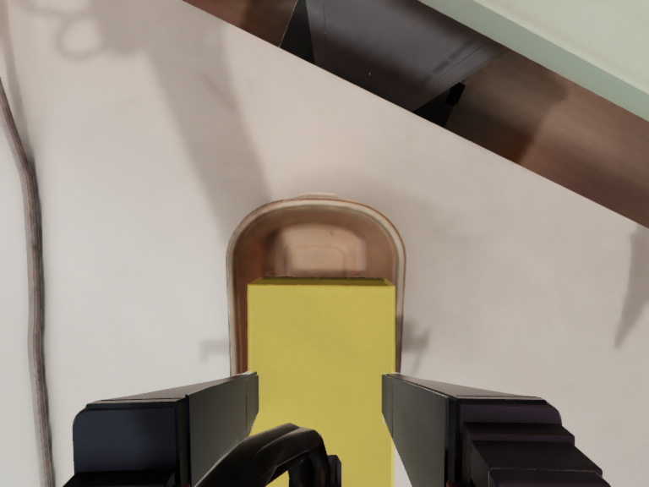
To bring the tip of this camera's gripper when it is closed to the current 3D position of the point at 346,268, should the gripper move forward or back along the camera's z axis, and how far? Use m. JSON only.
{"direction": "forward", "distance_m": 0.081}

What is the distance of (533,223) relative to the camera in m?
0.236

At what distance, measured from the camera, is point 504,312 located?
24.4 centimetres

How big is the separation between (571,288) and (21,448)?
0.482 metres

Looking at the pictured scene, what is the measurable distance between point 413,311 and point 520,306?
3.59 inches

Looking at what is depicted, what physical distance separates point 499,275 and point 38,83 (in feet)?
1.252

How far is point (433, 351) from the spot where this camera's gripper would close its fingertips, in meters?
0.135

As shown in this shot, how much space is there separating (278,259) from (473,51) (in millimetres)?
497

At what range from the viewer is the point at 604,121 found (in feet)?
3.179

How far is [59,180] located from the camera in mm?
217

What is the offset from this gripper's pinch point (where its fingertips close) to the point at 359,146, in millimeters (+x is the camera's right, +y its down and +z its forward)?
(29, -144, 71)

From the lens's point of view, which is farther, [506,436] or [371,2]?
[371,2]

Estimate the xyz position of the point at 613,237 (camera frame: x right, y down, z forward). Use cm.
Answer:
(24.0, -0.5, 24.0)

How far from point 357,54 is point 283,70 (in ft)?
1.645

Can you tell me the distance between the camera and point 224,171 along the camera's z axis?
0.221 m

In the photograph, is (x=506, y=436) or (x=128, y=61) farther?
(x=128, y=61)

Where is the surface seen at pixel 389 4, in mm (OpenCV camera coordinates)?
(101, -374, 452)

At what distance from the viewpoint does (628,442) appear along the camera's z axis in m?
0.264

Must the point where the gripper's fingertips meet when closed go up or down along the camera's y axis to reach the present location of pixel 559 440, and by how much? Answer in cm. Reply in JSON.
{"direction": "up", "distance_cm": 2.0}

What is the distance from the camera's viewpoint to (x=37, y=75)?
0.682 ft

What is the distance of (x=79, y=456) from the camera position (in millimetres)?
76

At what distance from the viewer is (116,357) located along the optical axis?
0.236 meters

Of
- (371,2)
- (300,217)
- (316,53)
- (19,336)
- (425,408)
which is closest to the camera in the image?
(425,408)

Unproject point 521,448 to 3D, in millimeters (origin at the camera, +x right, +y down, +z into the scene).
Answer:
(47, 49, 69)

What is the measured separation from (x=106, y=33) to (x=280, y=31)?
85.6 centimetres

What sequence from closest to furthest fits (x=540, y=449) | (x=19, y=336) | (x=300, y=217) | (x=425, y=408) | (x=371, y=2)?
(x=540, y=449)
(x=425, y=408)
(x=300, y=217)
(x=19, y=336)
(x=371, y=2)

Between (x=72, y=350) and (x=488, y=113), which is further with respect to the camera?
(x=488, y=113)
